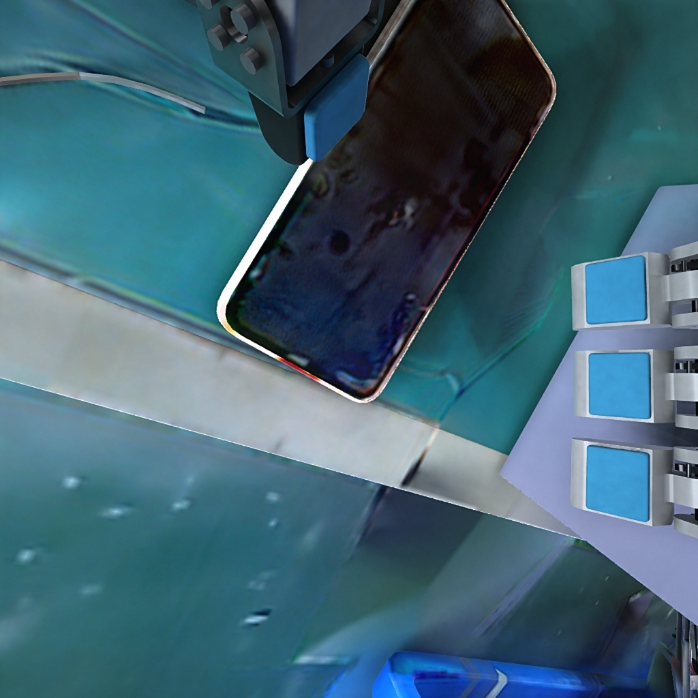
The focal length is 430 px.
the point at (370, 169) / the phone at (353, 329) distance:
2.3 inches
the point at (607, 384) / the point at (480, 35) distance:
5.4 inches
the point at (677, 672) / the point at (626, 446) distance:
12.7 inches
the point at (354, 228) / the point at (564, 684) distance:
15.9 inches
